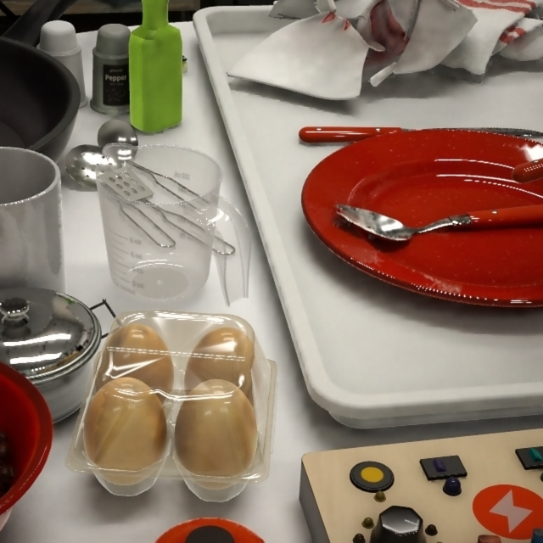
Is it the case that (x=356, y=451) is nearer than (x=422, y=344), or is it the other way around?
(x=356, y=451)

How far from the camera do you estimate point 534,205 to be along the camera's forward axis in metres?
0.916

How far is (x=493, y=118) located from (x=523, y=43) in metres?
0.125

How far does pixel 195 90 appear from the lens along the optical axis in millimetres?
1117

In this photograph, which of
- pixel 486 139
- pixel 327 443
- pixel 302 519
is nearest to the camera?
pixel 302 519

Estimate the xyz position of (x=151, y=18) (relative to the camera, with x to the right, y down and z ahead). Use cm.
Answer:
(-9.7, -20.5, 99.3)

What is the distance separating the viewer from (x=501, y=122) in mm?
1071

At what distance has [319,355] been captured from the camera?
722mm

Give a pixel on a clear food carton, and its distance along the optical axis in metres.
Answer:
(225,399), 0.617 metres

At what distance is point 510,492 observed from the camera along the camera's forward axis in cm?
63.0

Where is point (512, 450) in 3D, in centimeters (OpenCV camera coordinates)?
(12.9, 9.6, 65.8)

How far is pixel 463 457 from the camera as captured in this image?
0.652m

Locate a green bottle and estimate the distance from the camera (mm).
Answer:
(147,86), 1012 mm

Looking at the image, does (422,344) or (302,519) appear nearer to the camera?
(302,519)

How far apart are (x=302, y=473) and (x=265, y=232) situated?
0.786 ft

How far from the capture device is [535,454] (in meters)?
0.648

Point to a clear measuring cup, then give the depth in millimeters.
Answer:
[159, 244], 775 millimeters

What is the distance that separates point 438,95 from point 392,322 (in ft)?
1.241

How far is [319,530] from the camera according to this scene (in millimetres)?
615

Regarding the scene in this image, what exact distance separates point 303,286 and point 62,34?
35.4 centimetres
